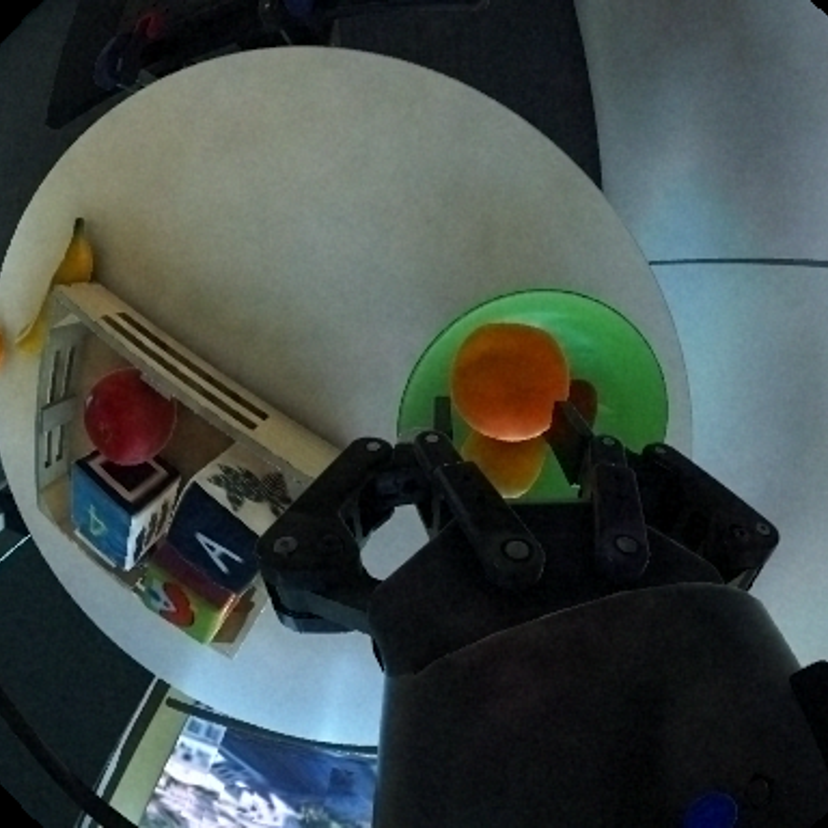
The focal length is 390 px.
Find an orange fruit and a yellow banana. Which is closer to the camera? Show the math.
Orange fruit: at (486, 380), depth ≈ 19.5 cm
Yellow banana: at (76, 251), depth ≈ 22.2 cm
Comparison: 19.5 < 22.2
Closer to the camera: orange fruit
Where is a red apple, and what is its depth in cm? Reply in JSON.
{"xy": [123, 415], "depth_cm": 21.7}
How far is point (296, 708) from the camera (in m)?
0.448
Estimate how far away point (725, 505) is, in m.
0.087
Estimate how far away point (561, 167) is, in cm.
22.3
